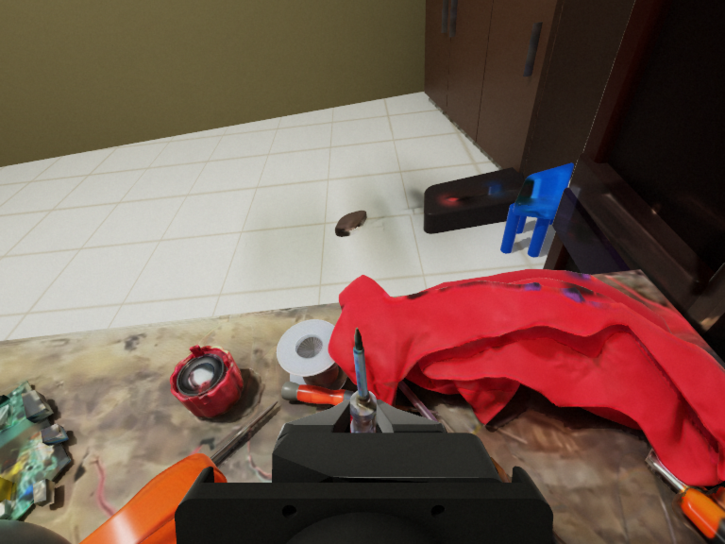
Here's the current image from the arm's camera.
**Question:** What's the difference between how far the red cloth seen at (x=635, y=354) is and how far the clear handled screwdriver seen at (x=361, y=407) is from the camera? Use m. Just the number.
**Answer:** 0.057

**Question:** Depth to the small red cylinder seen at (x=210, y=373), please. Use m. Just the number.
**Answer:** 0.284

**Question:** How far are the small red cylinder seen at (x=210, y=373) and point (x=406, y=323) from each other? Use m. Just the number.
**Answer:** 0.161

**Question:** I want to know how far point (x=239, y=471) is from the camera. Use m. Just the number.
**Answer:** 0.264

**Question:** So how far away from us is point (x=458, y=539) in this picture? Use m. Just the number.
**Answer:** 0.097

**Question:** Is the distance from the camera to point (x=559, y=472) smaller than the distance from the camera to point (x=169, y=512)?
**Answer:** No

